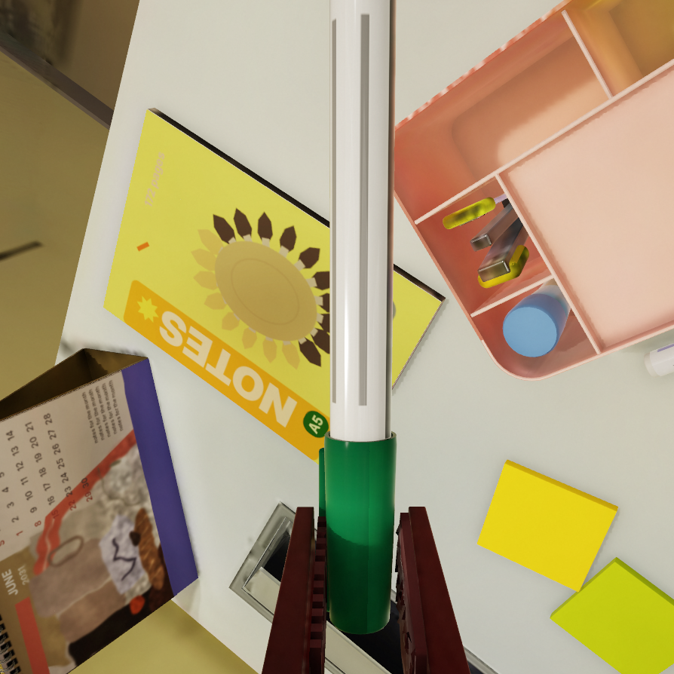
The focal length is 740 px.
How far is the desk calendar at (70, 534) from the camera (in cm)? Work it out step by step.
Actual span: about 24.1 cm
Edges: (35, 378), (97, 652)
Span in pixels = sqrt((97 - 35)^2 + (652 - 378)^2) = 281 px
Distance = focal length * actual span / span in pixels = 740 * 24.1 / 281 = 63.5 cm
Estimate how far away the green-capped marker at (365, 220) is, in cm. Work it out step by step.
Actual span: about 1.3 cm
Edges: (329, 220), (393, 220)
Span in pixels = 393 - 329 = 64 px
Distance = focal length * actual span / span in pixels = 740 * 1.3 / 64 = 15.0 cm
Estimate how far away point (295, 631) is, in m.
0.133
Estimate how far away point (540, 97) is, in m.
0.384
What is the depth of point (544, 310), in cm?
35.0
